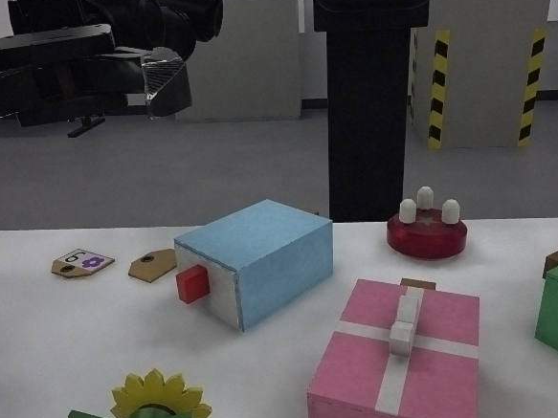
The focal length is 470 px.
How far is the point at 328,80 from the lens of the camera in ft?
2.86

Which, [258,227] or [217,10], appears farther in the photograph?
[217,10]

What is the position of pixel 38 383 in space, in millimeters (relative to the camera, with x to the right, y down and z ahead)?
(-158, 115, 313)

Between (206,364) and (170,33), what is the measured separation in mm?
448

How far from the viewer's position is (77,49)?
32.4 cm

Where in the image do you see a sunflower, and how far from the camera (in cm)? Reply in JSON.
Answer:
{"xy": [167, 407], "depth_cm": 17.1}

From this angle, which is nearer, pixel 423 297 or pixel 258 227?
pixel 423 297

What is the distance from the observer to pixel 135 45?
494mm

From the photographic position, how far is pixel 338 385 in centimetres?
22.2

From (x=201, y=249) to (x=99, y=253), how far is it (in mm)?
174

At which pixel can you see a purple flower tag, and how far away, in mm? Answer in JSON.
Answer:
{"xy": [77, 264], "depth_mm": 454}

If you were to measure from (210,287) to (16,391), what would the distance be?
0.14 metres

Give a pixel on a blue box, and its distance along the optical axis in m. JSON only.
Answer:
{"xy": [257, 238], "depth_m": 0.368}

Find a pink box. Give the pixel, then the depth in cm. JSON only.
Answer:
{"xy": [396, 377], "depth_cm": 22.4}

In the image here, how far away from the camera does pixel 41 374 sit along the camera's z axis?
32.0 centimetres

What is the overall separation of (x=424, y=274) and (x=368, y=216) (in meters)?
0.56

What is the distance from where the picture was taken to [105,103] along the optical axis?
0.35 m

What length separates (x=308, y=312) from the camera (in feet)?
1.20

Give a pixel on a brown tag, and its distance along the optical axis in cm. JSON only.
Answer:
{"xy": [167, 258], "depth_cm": 45.4}

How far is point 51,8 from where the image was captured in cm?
36.2

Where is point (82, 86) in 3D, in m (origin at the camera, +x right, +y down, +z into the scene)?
(-0.141, -0.088, 0.342)

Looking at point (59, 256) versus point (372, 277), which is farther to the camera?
point (59, 256)
